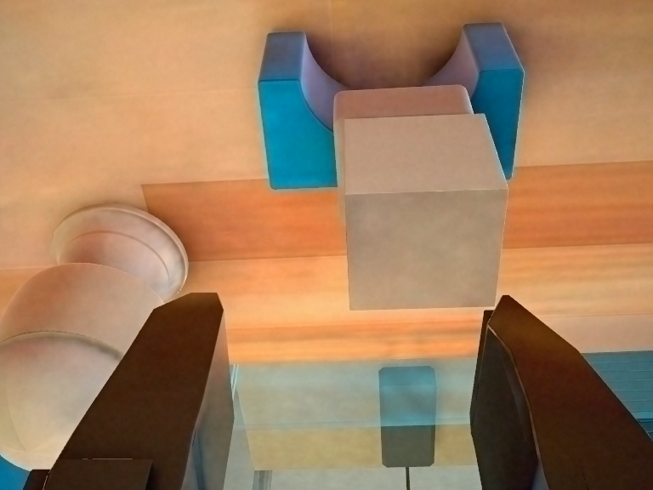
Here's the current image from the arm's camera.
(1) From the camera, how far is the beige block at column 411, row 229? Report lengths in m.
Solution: Close to 0.138 metres.
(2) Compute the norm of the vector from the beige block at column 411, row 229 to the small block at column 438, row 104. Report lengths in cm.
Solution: Estimated: 3.5 centimetres.
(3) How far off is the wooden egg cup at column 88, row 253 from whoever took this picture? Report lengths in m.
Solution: Estimated at 0.217 metres.
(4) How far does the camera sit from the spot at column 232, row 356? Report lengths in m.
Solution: Roughly 0.265 metres from the viewpoint.
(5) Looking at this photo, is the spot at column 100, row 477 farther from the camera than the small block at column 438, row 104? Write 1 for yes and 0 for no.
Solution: 0
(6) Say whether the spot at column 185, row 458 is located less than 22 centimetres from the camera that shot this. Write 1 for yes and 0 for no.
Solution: 1
